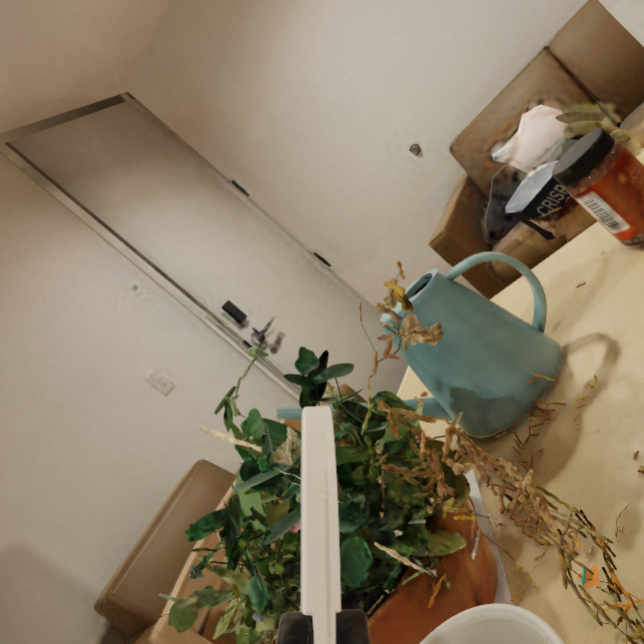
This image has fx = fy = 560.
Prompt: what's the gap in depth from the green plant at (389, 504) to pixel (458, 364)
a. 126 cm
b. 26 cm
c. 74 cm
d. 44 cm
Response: b

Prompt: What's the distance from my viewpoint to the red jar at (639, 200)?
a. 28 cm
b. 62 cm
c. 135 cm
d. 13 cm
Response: b

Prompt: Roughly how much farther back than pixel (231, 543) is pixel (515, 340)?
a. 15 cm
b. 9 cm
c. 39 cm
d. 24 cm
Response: d

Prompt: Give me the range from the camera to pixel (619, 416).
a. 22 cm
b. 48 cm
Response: b

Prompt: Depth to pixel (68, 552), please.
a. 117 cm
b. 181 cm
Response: b

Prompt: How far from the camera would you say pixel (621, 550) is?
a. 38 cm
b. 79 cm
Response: a

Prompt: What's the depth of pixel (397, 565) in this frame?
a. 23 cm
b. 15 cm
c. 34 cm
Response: c

